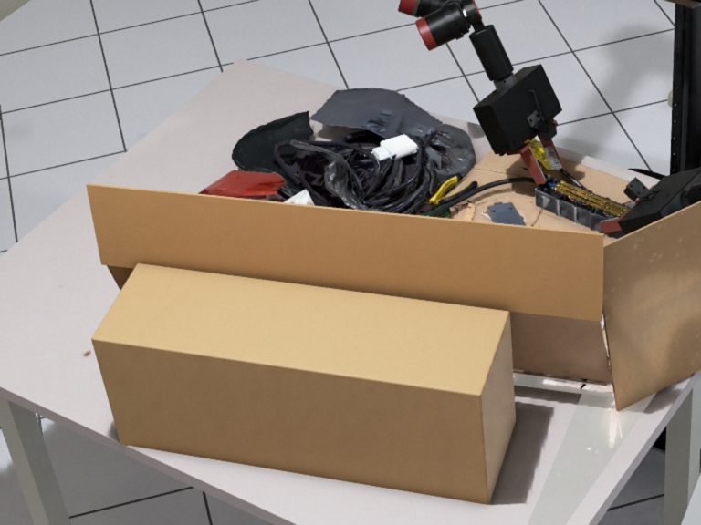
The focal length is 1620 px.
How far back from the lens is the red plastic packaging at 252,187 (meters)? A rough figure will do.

2.7

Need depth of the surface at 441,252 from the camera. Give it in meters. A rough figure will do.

2.2

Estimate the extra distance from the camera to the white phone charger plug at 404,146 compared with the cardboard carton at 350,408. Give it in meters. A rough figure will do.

0.6

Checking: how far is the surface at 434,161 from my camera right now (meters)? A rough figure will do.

2.8

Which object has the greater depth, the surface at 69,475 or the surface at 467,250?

surface at 69,475

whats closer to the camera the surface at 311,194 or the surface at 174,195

surface at 174,195

